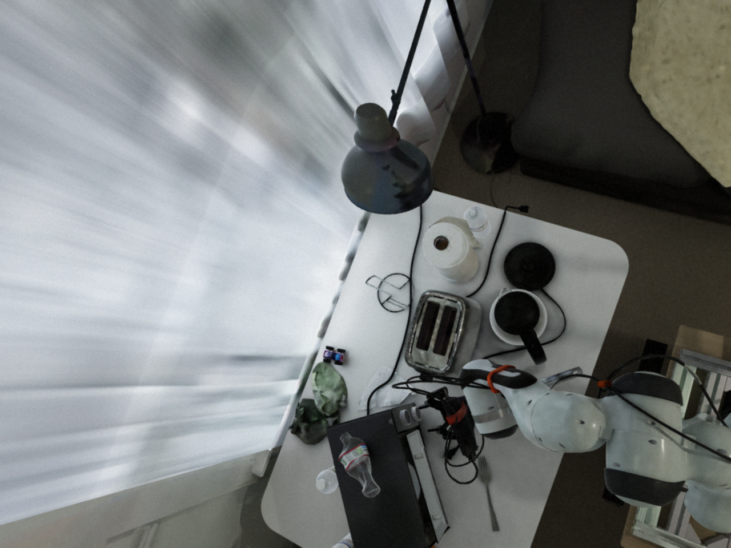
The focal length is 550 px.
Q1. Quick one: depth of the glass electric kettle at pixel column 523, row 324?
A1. 4.6 feet

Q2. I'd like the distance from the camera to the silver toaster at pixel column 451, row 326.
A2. 5.3 feet

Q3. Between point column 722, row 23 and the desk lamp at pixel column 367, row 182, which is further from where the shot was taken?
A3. Point column 722, row 23

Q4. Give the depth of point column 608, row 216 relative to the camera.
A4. 7.5 feet

